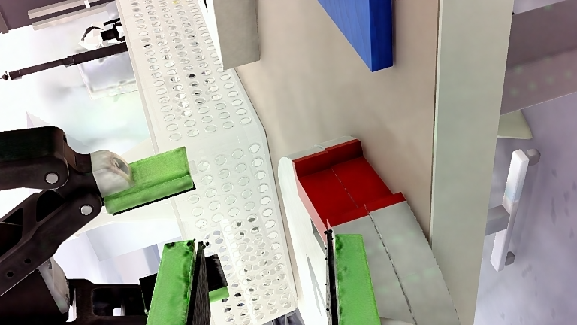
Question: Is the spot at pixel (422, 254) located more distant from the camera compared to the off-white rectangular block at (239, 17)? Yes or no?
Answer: No

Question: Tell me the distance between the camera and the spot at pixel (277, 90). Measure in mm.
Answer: 362 mm

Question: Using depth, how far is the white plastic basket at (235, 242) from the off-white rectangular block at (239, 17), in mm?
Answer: 194 mm

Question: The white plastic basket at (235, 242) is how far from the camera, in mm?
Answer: 490 mm

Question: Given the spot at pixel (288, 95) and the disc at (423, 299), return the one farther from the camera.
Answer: The spot at pixel (288, 95)

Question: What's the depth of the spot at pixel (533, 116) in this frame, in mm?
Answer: 1862 mm

